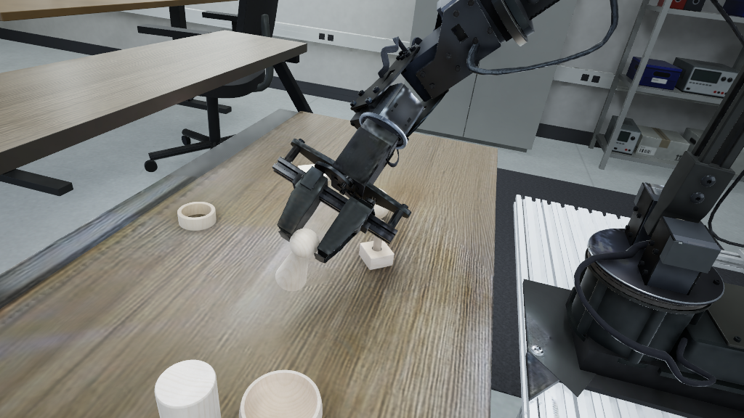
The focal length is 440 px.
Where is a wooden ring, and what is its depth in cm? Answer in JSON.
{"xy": [200, 220], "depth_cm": 48.6}
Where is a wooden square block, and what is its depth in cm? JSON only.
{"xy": [386, 260], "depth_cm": 46.5}
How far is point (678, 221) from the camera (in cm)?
32.1
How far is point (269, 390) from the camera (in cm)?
27.0
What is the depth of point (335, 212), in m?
0.557
